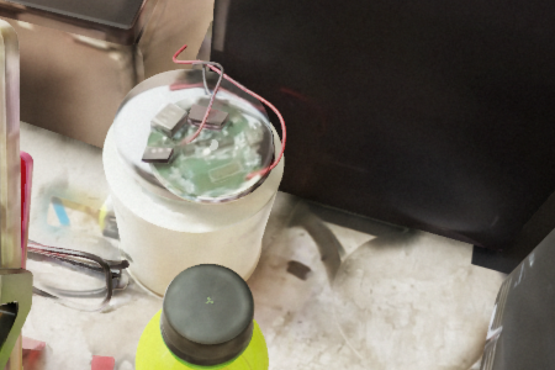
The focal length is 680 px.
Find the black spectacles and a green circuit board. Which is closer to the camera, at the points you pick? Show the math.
Black spectacles: pixel (121, 283), depth ≈ 40.3 cm
Green circuit board: pixel (228, 167), depth ≈ 32.4 cm
Depths: 32.4 < 40.3
Answer: green circuit board
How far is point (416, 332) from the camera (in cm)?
42.0
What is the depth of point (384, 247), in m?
0.446
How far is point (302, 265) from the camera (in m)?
0.435
